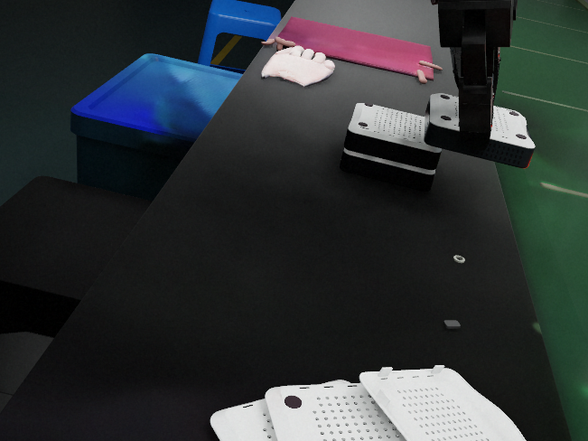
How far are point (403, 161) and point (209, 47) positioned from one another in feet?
6.352

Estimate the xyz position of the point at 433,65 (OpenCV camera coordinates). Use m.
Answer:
(0.237, -0.263, 1.219)

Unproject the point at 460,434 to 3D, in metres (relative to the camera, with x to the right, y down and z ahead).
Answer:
(0.100, 0.129, 0.429)

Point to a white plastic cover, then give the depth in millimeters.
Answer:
[449,438], 419 millimeters

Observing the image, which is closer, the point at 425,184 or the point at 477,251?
the point at 477,251

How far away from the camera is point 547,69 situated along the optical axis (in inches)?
55.66

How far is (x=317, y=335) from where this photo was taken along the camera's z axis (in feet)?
1.698

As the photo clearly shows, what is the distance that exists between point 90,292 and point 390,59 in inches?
32.86

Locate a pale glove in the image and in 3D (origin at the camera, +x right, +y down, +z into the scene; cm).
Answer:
(291, 60), at (-0.4, -23.5, 105.4)

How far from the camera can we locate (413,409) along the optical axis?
1.403ft

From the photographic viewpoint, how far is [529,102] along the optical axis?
3.856 ft

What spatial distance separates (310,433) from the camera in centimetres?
40.2

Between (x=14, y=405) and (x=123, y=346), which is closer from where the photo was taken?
(x=14, y=405)

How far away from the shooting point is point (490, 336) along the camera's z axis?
0.556 metres

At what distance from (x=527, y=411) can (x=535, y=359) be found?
2.56 inches

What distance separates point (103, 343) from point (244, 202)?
0.793 feet

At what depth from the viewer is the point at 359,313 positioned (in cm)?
55.2

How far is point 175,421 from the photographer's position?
42.1 centimetres

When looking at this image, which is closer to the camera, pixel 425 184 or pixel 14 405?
pixel 14 405
